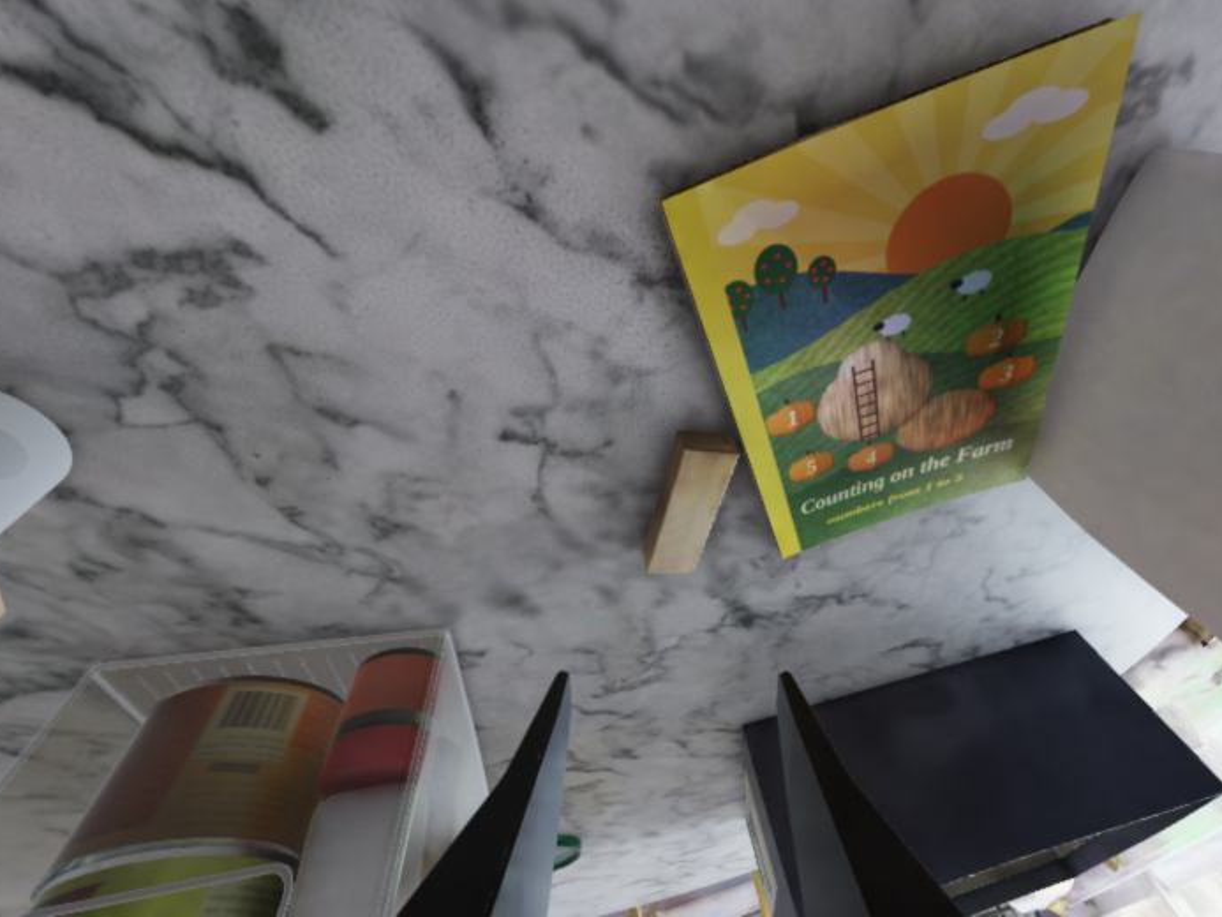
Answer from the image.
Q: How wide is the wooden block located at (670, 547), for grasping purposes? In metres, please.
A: 0.027 metres
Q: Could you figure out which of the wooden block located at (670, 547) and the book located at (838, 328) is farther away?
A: the wooden block
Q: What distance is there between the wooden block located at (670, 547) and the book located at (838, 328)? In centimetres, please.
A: 12.0 centimetres
